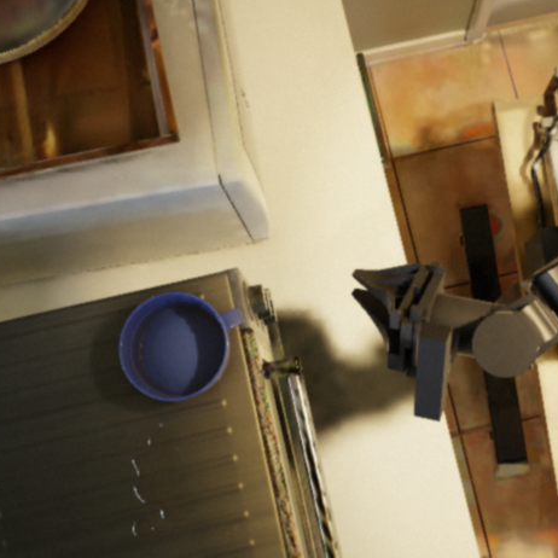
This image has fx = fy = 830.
> Would a 190 millimetres slot accommodate the blue cup widthwise?
yep
> how far away is the blue cup from the camera in this shot
I need it in millimetres.
around 839 millimetres
